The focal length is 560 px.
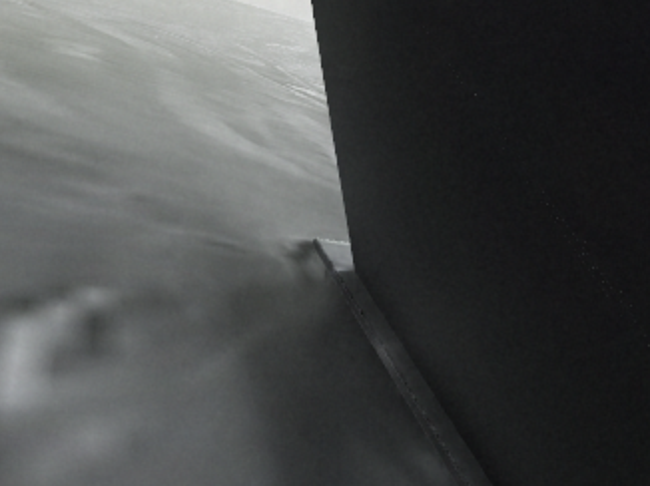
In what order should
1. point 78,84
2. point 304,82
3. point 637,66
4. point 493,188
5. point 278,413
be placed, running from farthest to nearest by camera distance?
point 304,82, point 78,84, point 278,413, point 493,188, point 637,66

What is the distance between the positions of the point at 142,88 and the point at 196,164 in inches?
3.24

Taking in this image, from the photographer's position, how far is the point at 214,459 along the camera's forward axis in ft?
0.254

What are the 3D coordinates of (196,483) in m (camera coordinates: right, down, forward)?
(-0.017, 0.031, 0.073)

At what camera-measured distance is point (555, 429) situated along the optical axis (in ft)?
0.203

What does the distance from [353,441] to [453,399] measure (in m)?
0.017

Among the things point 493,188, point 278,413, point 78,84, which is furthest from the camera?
point 78,84

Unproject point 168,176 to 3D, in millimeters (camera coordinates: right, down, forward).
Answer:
(-45, -19, 160)

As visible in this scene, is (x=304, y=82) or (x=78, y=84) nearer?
(x=78, y=84)

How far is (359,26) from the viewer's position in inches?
3.21

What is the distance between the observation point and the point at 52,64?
22.7 centimetres

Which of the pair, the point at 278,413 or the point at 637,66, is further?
the point at 278,413

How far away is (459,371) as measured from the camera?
8.5 centimetres

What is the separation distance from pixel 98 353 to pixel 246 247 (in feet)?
0.173

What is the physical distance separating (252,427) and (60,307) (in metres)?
0.039

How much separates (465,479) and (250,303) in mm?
51

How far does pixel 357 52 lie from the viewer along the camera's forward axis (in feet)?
0.281

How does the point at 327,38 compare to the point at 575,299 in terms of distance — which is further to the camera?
the point at 327,38

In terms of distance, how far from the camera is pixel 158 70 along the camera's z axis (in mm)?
275

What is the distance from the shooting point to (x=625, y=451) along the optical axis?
0.167 feet

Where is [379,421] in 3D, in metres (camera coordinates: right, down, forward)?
(0.009, 0.030, 0.095)

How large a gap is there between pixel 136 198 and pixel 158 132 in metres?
0.058

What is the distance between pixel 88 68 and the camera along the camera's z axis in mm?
238
